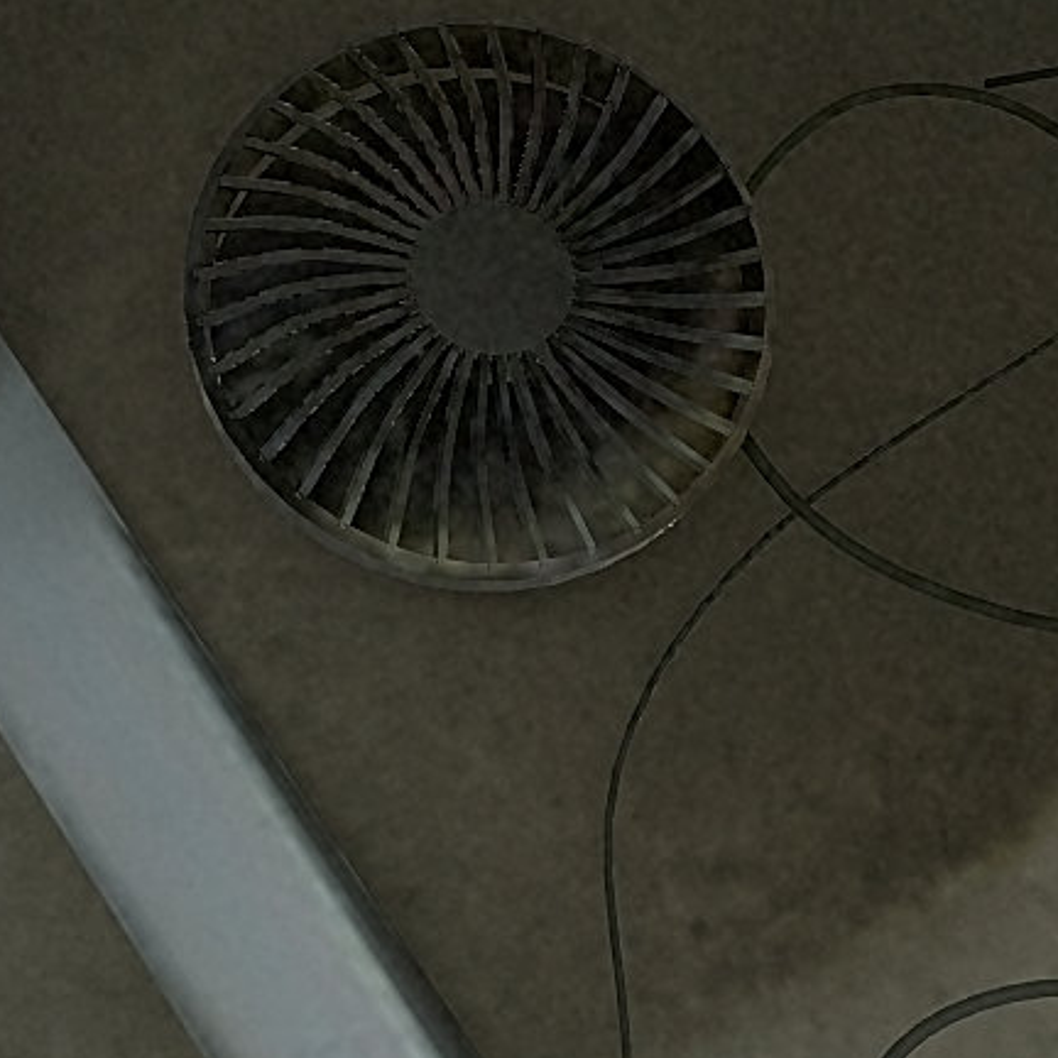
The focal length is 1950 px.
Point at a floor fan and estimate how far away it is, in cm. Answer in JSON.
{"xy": [540, 265], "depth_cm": 67.7}
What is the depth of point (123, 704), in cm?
65.8
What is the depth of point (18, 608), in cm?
66.5
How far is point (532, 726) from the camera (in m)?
0.707
